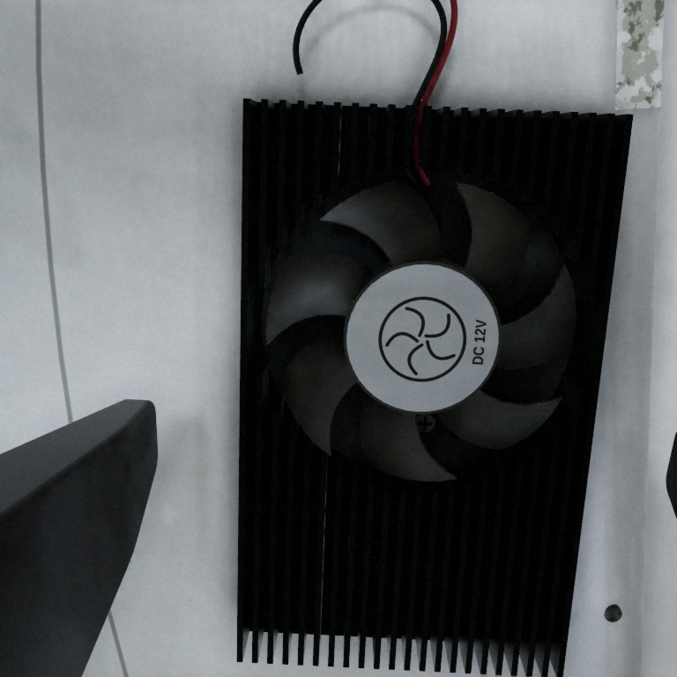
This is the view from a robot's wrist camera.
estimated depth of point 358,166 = 12.1 cm
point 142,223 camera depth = 12.8 cm
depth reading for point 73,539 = 8.4 cm
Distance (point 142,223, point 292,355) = 3.3 cm
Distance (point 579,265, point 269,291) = 4.9 cm
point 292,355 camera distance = 12.9 cm
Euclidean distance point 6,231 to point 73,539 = 6.5 cm
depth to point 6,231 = 12.8 cm
